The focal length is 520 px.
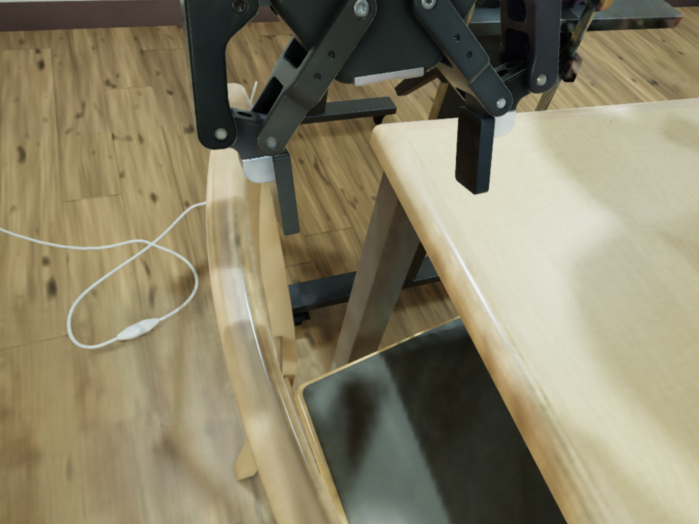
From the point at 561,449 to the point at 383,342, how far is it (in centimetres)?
94.1

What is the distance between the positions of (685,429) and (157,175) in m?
1.458

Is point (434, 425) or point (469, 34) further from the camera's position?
point (434, 425)

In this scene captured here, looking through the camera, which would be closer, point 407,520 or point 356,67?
point 356,67

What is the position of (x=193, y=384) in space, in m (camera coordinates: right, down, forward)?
(-0.348, 0.273, 1.149)

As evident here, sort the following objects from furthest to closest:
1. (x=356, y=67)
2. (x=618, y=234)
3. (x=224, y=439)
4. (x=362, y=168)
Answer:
(x=362, y=168)
(x=224, y=439)
(x=618, y=234)
(x=356, y=67)

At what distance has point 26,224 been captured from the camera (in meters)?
1.347

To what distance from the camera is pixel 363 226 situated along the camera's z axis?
1.530 metres

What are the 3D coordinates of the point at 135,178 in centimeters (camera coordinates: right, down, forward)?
(-62.7, -24.3, 150.7)

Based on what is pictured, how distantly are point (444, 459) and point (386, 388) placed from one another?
0.386ft

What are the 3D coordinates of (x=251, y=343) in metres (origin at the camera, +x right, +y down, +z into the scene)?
(-0.046, 0.038, 0.244)

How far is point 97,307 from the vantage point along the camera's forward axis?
1.229 meters

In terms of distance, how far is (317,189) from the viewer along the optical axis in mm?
1598

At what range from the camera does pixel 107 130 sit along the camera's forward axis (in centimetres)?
161.6

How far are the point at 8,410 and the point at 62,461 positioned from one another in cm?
16.7

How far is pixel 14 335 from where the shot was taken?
115.4cm

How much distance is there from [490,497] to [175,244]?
3.401 ft

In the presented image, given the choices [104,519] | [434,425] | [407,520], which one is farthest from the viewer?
[104,519]

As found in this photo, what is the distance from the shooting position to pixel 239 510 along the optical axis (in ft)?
3.300

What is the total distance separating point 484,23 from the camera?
27.39 inches

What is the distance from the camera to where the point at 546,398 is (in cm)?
37.8

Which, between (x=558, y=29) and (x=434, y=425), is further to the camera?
(x=434, y=425)

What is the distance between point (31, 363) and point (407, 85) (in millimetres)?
978
